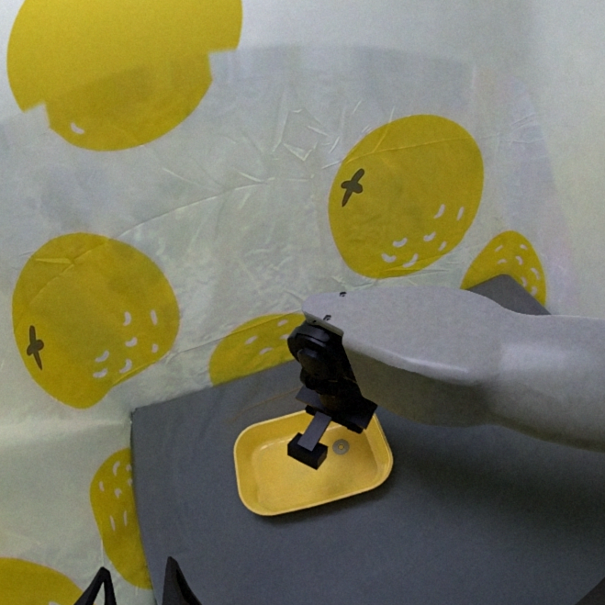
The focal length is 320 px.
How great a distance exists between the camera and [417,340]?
0.703 feet

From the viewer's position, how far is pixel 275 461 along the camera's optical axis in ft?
1.717

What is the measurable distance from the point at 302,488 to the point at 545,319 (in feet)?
1.513

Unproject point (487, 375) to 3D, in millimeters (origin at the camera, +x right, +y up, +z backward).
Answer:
(122, -48, -180)

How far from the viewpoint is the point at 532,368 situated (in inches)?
6.55

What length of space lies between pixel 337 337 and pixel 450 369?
113 millimetres

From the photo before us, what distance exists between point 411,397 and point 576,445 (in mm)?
139

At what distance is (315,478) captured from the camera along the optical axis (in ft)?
1.596

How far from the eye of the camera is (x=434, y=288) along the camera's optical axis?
24.5 cm

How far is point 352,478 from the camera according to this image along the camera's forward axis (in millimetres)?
473

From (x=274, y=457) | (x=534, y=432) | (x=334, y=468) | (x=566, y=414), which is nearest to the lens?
(x=566, y=414)

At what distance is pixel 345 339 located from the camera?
24.2 centimetres

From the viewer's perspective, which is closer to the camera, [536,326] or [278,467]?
[536,326]

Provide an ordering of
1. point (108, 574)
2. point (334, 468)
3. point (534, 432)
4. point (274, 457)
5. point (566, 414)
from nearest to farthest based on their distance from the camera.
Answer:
point (566, 414), point (534, 432), point (108, 574), point (334, 468), point (274, 457)

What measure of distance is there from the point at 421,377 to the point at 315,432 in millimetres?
191

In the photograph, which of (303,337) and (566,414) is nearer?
(566,414)

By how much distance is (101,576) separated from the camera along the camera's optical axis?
19.4cm

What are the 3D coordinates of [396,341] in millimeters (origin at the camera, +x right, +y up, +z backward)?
(67, -28, -220)

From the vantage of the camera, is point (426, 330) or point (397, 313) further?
point (397, 313)

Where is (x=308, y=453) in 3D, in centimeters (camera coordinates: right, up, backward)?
(0.6, -17.3, -33.3)

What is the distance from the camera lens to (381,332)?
9.11 inches

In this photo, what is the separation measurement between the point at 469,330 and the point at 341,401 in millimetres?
194

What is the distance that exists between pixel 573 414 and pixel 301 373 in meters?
0.246
